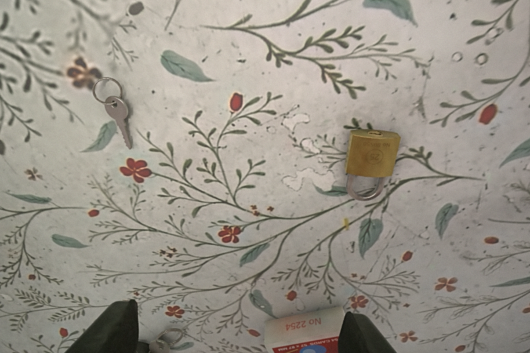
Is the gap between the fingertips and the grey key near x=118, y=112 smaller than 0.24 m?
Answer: Yes.
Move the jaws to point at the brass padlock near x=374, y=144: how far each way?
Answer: 0.066 m to the right; 0.008 m up.
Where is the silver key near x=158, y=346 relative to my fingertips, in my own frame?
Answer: 0.068 m to the left; 0.173 m down; 0.110 m forward.
